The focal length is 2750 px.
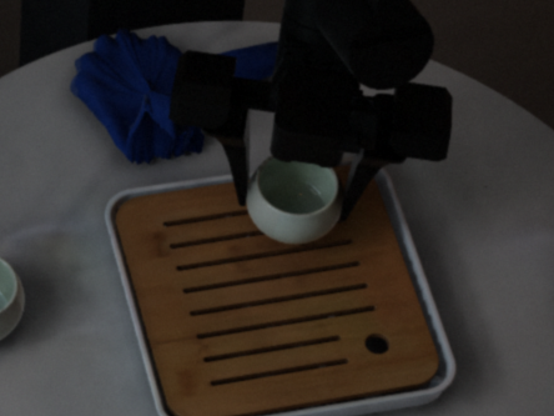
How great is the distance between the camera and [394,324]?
6.143 ft

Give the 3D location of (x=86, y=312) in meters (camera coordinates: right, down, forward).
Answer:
(-0.130, 0.072, 1.882)

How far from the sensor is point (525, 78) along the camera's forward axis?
3.039 meters

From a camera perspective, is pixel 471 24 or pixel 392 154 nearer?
pixel 392 154

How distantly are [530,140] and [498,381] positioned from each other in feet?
0.710

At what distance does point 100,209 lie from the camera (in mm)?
1937

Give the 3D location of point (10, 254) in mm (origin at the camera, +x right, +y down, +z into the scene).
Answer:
(-185, 32, 1906)

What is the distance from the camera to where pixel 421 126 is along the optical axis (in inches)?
71.57

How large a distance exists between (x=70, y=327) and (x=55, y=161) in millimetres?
144

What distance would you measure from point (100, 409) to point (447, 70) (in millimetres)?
400

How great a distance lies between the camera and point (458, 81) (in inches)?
80.36

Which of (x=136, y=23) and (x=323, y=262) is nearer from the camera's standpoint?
(x=323, y=262)

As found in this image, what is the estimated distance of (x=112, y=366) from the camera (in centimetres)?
185.7

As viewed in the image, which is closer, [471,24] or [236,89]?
[236,89]

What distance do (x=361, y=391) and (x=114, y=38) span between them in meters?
0.363

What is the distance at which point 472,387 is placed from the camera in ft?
6.154

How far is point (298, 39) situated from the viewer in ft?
5.881
